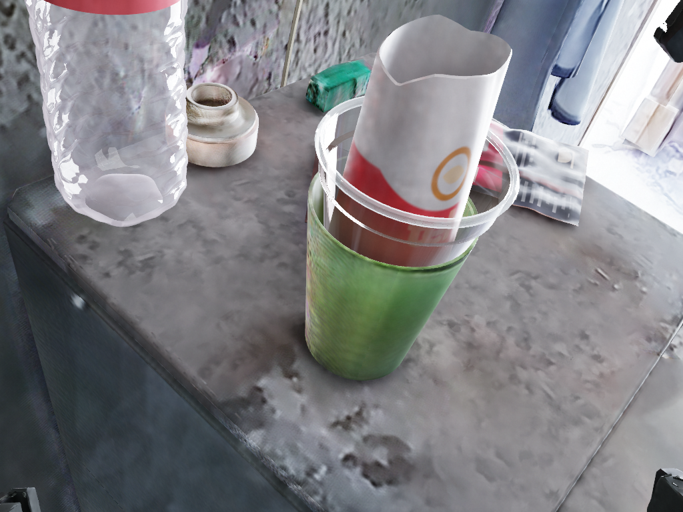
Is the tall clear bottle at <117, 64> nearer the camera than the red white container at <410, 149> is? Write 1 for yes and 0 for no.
0

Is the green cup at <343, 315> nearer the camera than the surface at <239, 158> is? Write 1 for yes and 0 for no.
1

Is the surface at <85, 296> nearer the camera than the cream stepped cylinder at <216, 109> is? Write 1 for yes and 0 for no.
1

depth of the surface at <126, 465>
Maybe 388 mm.

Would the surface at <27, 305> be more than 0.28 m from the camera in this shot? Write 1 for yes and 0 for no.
1

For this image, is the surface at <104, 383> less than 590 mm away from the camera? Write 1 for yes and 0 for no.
1

